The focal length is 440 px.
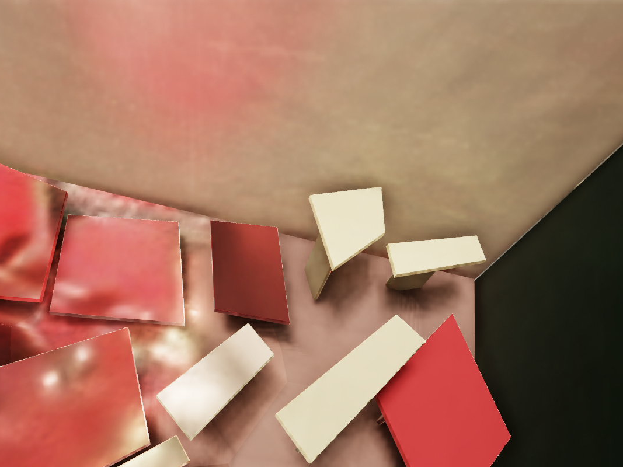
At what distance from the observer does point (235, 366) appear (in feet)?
0.374

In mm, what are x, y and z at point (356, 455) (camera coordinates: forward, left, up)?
(140, -14, -70)

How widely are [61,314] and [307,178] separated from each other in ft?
0.288

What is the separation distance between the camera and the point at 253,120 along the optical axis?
0.442 feet

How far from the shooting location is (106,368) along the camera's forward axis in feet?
0.384

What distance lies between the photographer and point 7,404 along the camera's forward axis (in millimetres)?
108

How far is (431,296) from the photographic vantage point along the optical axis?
0.180 meters

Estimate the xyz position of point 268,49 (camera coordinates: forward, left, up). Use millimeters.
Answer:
(115, 11, 48)

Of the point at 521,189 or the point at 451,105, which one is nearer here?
the point at 451,105

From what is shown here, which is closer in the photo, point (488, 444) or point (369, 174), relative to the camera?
point (488, 444)

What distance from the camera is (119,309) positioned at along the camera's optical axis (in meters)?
0.140

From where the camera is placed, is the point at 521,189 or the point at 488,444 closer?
the point at 488,444

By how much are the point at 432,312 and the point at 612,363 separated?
7.7 cm

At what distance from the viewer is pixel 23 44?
124 millimetres

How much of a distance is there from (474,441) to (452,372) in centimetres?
1.9

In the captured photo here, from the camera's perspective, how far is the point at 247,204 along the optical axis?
16.8 cm

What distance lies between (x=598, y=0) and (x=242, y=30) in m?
0.081
